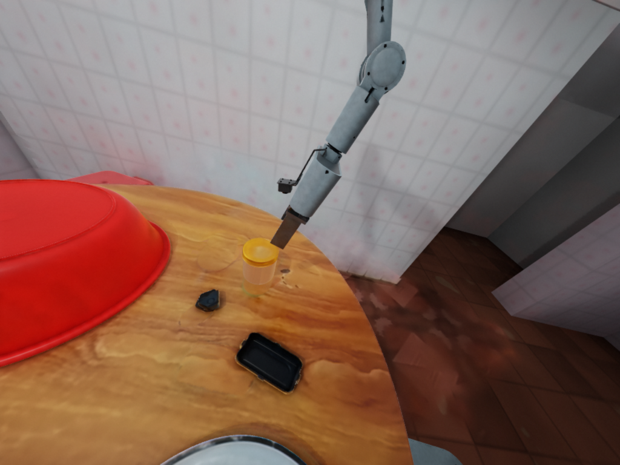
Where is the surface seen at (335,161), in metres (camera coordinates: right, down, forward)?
(0.043, -0.119, 0.299)

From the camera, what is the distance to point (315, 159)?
0.812 feet

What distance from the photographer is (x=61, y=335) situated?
288mm

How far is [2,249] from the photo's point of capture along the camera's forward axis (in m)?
0.252

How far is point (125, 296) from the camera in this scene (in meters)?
0.353

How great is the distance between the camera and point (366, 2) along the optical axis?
23.5cm

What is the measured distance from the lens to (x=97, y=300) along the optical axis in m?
0.316

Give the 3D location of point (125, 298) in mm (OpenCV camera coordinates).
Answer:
(-361, 130, 351)

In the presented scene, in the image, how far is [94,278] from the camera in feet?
1.008

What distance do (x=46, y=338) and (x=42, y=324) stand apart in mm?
25

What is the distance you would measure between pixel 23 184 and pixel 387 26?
2.316 ft

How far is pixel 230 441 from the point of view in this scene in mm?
228

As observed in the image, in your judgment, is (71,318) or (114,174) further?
(114,174)

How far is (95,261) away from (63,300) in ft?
0.213

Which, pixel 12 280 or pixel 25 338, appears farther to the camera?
pixel 25 338

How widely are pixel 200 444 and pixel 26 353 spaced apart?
29.9 centimetres
